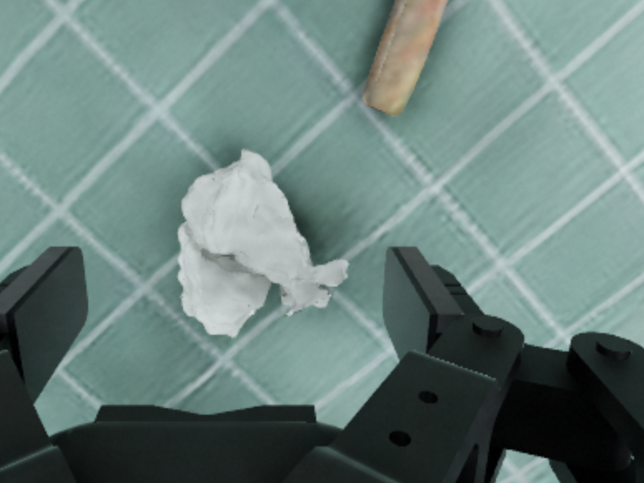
**Question:** In this picture, how far from the camera is the wooden stick near <400, 49>?
A: 0.146 m
B: 0.568 m
C: 1.123 m
D: 0.288 m
**Answer:** A

**Question:** I'm wondering how far the point at <197, 243> is from the crumpled tissue near <238, 234>.
A: 0.016 m
B: 0.028 m
**Answer:** A

**Question:** Find the distance between the crumpled tissue near <238, 234> and the camera.
A: 0.141 m
B: 0.269 m
**Answer:** A

**Question:** Would you say the point at <596, 280> lies more than 0.1 m from where the camera is?
A: Yes
B: No
**Answer:** A

**Question:** quick check: the point at <463, 17> or the point at <253, 457> closer to cam?
A: the point at <253, 457>
B: the point at <463, 17>
**Answer:** A

**Question:** Tell me how far into the scene the point at <197, 243> sits, measured from the camera.
A: 0.150 m
B: 0.093 m
C: 0.057 m
D: 0.035 m
**Answer:** A

